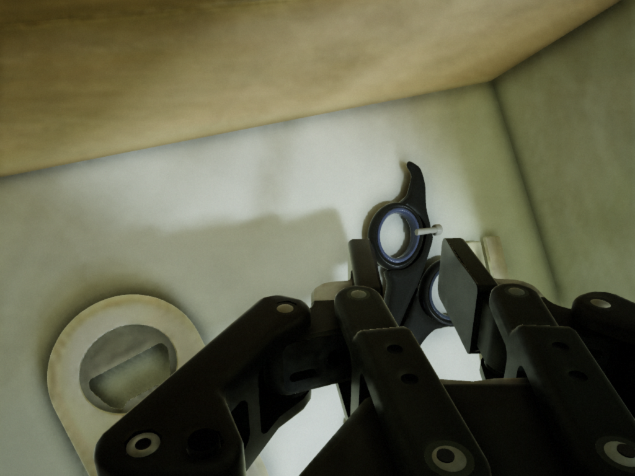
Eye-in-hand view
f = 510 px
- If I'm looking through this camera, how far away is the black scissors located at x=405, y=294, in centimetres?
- 21.3 centimetres
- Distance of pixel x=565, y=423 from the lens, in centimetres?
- 7.9 centimetres
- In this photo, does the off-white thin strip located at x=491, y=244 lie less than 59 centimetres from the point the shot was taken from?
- Yes
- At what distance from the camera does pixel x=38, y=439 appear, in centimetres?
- 16.5 centimetres
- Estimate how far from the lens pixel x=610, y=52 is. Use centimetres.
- 19.6 centimetres
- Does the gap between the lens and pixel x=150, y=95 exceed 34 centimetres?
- No
